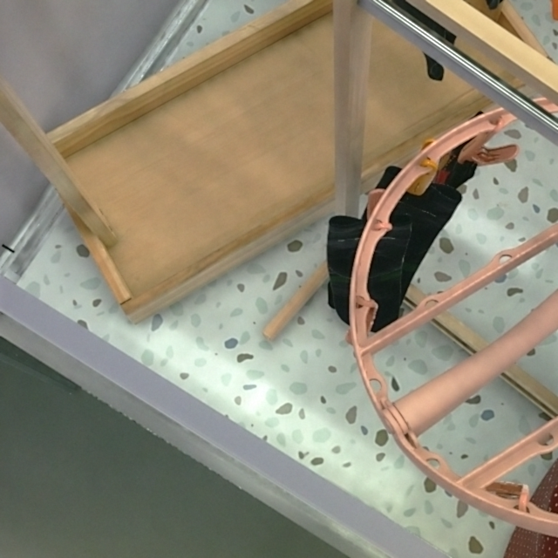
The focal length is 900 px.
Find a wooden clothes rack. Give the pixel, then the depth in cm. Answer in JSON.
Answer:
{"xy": [161, 201], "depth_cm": 106.1}

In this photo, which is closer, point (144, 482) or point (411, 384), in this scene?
point (411, 384)

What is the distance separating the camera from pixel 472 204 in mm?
1051

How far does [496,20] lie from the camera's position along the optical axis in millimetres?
1071

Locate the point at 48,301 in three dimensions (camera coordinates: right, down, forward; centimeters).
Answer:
(-26.6, 2.6, 104.2)

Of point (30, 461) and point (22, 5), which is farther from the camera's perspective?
point (30, 461)

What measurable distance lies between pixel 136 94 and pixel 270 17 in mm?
183

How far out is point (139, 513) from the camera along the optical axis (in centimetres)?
173.8

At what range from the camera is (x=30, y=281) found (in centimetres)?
104.9

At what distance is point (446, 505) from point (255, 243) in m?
0.35

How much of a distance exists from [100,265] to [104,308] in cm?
6.6

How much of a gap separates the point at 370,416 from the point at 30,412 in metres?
1.00

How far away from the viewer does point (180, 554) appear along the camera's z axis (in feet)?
5.63

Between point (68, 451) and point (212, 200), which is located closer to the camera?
point (212, 200)

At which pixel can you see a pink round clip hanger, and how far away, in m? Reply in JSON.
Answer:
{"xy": [442, 391], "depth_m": 0.566}

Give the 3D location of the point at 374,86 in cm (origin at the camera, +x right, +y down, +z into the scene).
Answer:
(11.5, -23.2, 108.6)

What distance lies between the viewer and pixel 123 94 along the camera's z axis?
1.04 meters

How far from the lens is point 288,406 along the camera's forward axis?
100.1 centimetres

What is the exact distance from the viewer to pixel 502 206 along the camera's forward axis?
1.05 metres
